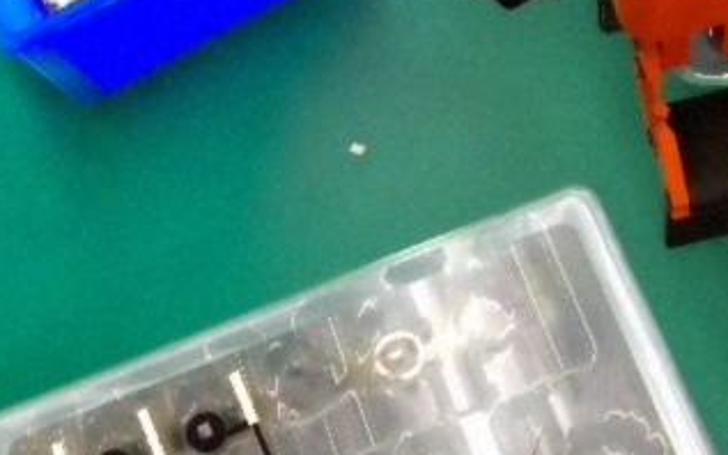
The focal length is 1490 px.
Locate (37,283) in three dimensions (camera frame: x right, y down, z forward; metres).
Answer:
(-0.118, 0.020, 0.538)

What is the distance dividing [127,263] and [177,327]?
3.3 centimetres

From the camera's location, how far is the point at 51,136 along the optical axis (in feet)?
1.85

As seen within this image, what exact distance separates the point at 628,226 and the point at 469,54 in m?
0.09

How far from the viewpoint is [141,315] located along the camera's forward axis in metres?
0.52

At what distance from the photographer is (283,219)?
528 mm

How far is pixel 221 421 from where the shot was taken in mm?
491

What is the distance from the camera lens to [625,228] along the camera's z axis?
1.638 ft

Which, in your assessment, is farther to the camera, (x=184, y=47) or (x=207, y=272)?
(x=184, y=47)

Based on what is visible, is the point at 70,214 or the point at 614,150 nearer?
the point at 614,150

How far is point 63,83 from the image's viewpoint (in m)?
0.55

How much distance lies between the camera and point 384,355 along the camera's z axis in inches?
19.32

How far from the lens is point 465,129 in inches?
20.81

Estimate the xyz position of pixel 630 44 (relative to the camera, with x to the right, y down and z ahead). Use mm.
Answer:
(93, -64, 530)

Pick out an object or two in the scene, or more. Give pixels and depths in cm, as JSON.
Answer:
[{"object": "black disc", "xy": [205, 435], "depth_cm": 48.9}]

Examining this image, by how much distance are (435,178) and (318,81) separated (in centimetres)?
6.2

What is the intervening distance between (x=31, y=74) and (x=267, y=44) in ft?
0.31
